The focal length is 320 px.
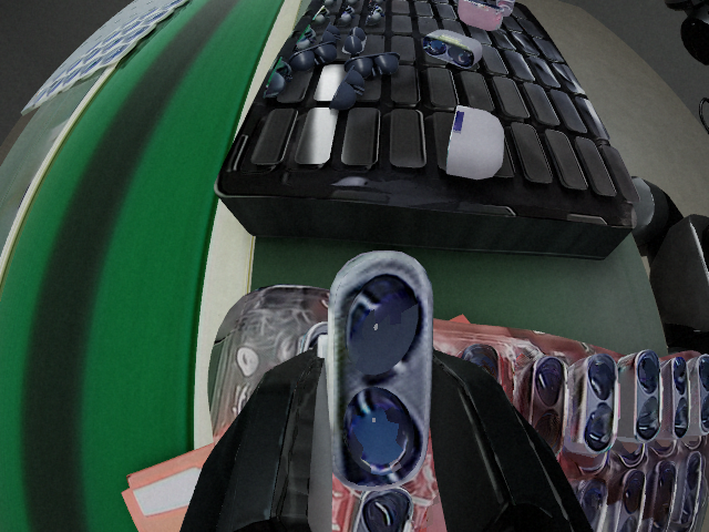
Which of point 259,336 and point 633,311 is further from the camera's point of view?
point 633,311

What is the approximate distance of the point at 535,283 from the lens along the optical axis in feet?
0.703

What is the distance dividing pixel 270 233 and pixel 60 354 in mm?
263

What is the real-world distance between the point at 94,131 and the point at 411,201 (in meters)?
0.542

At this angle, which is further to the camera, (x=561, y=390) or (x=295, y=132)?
(x=295, y=132)

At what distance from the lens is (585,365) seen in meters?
0.133

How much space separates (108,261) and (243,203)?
0.191m

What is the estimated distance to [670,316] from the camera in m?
0.229

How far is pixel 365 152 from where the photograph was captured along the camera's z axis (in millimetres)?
199

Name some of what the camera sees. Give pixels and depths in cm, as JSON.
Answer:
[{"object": "slate blue double cup", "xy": [351, 44], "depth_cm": 25.2}]

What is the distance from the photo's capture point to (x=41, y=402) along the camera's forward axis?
0.630 feet

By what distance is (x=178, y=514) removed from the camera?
150 mm

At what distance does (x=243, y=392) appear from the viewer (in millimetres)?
145

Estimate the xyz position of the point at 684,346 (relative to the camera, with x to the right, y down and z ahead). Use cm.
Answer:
(38.1, 9.3, 21.5)

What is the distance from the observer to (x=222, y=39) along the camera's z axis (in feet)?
1.485

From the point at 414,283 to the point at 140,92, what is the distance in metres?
0.591

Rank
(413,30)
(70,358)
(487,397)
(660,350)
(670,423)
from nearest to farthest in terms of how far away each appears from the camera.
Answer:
1. (487,397)
2. (670,423)
3. (660,350)
4. (70,358)
5. (413,30)

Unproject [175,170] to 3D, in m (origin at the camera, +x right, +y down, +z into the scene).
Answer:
(-0.196, -0.105, 0.299)
